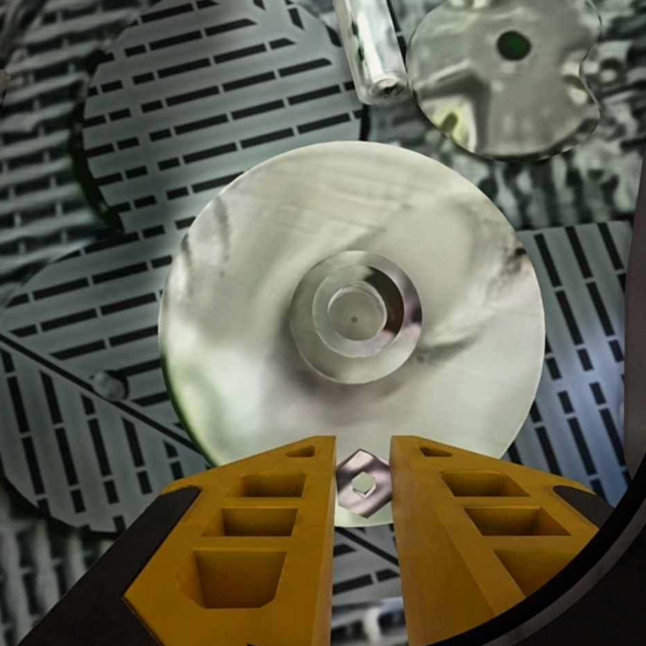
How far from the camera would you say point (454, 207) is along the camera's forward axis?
0.163 meters

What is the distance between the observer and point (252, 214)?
164 mm

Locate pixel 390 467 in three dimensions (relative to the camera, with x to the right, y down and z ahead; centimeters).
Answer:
(1.5, 3.1, 9.9)

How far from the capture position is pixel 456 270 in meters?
0.159

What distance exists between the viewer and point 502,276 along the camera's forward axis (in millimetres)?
160

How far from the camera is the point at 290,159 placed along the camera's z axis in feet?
0.548

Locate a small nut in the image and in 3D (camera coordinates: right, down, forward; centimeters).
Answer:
[351,468], at (0.6, 3.1, 9.7)

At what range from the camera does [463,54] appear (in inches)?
8.13

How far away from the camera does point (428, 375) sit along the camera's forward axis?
6.05 inches

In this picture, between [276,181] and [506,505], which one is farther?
[276,181]

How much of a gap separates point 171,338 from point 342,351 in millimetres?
72

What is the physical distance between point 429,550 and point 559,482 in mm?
24

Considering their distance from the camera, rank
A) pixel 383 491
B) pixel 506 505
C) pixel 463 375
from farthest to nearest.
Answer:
pixel 463 375 → pixel 383 491 → pixel 506 505

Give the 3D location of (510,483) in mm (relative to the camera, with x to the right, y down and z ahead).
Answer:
(30, 26, 72)

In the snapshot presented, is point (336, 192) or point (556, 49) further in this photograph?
point (556, 49)

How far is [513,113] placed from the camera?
0.204 metres

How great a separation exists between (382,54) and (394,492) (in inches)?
7.38

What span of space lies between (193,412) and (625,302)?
0.196 m
